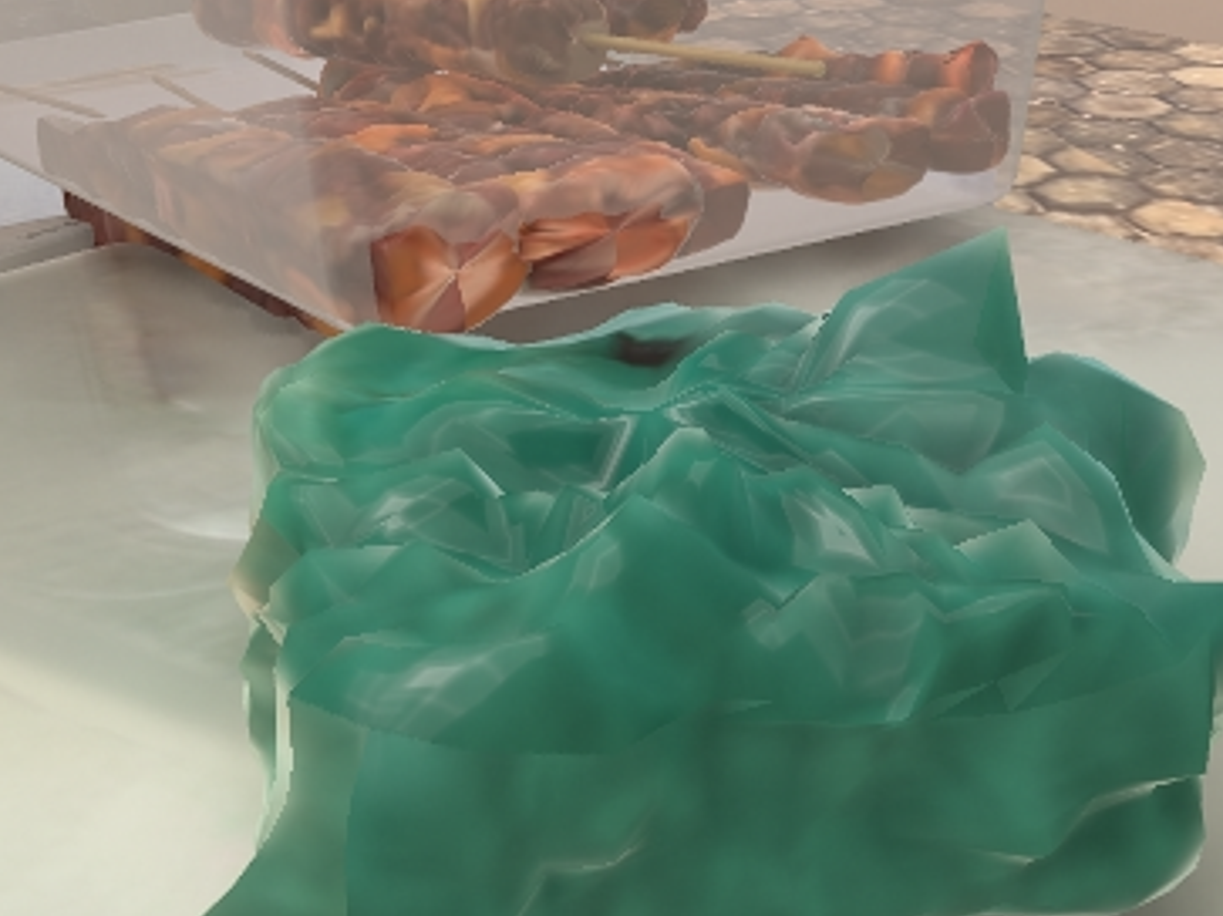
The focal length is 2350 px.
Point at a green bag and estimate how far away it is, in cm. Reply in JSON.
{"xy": [810, 756], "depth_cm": 42.0}
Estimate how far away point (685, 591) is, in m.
0.417
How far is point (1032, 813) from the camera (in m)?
0.417
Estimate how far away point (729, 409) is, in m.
0.480
